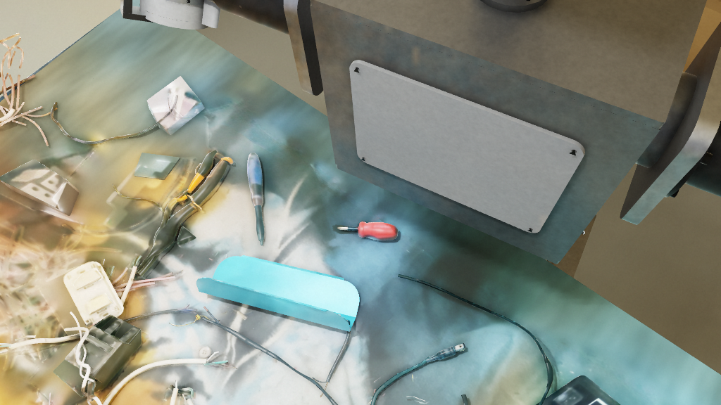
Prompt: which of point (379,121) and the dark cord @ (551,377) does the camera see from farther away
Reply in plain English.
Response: The dark cord @ (551,377) is further.

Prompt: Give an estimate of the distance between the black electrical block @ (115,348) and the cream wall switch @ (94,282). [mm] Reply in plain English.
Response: About 129 millimetres.

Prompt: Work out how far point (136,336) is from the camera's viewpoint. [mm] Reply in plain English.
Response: 772 millimetres or so.

